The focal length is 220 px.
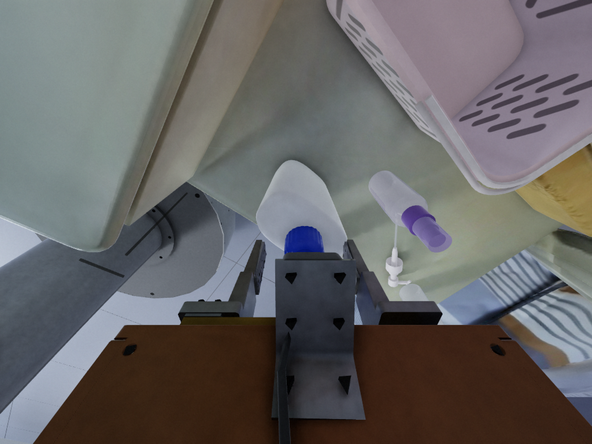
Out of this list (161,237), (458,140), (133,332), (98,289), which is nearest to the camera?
(133,332)

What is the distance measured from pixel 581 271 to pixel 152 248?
0.84m

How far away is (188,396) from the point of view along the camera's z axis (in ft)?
0.23

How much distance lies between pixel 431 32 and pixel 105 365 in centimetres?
34.7

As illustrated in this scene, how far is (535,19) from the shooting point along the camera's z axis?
0.21m

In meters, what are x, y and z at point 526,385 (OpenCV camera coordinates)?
(0.075, 0.053, 0.071)

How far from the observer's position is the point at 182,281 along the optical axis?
73.0cm

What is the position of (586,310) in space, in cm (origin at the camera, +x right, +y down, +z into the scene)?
(70.0, 21.4, 53.1)

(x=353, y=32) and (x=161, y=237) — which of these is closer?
(x=353, y=32)

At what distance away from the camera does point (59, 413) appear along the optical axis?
6.5cm

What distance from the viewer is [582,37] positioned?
7.35 inches

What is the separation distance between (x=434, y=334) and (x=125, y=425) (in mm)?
106

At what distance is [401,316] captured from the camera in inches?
3.95

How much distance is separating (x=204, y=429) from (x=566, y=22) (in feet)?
1.22

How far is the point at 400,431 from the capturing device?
0.06m

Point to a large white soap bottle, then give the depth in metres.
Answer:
(281,202), 0.176 metres

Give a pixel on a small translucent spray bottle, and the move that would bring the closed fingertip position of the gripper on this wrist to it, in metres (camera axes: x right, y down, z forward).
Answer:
(392,204), offset (0.094, -0.039, 0.060)

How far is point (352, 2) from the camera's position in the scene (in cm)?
12.5

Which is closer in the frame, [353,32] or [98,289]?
[353,32]
